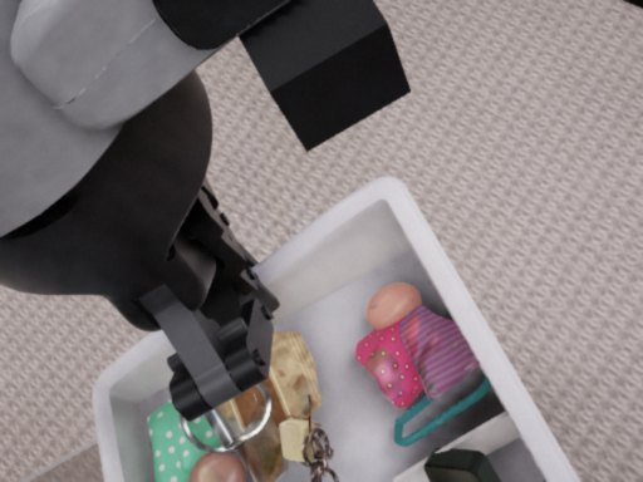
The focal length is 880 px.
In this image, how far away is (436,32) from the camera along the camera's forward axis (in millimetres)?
608

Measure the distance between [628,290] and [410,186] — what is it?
0.150 meters

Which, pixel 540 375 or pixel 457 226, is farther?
pixel 457 226

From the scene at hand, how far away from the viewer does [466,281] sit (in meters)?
0.539

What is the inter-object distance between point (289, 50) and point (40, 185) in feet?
0.169

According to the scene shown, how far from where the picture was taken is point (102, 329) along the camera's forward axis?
595 mm

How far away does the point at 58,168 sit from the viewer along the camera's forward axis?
0.517ft

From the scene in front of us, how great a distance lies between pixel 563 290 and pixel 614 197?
67mm

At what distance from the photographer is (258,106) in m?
0.625

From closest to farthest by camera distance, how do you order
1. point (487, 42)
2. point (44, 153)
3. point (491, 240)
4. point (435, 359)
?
point (44, 153) → point (435, 359) → point (491, 240) → point (487, 42)

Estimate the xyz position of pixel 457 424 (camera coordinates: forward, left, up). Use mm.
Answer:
(322, -50, -68)

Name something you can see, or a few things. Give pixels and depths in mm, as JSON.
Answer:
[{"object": "dark metal links", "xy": [322, 453], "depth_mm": 289}, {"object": "yellow tag", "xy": [288, 433], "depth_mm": 313}, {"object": "pink purple charm", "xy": [422, 335], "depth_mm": 317}]

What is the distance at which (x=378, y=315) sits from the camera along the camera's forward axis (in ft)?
1.078

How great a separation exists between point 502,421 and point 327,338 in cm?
9.2

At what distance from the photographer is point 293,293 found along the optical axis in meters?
0.336

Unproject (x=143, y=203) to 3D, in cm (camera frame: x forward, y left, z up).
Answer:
(19.3, 3.9, 0.8)

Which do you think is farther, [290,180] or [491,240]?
[290,180]

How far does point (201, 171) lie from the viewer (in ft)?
0.684
